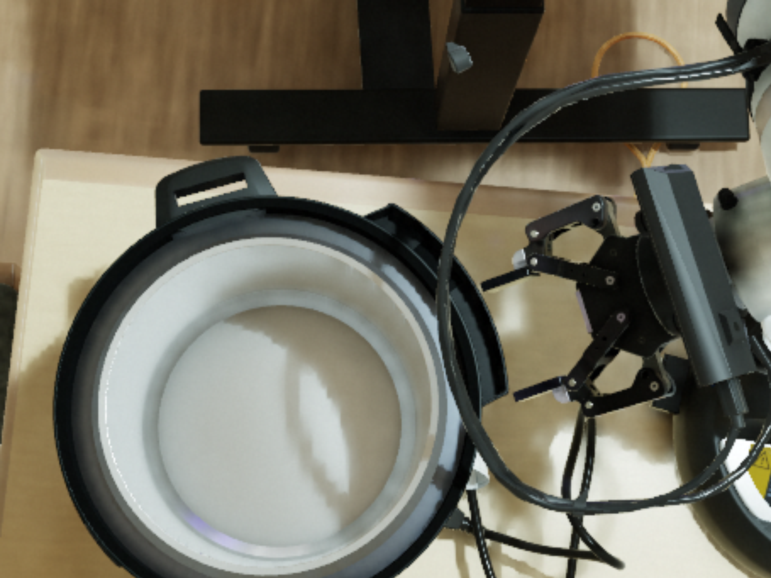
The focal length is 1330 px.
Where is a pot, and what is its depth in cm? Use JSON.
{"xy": [310, 392], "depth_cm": 100.7}
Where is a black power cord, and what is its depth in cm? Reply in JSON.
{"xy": [475, 478], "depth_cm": 104.1}
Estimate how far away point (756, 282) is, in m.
0.810
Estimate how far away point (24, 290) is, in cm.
107.6
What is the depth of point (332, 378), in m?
1.010
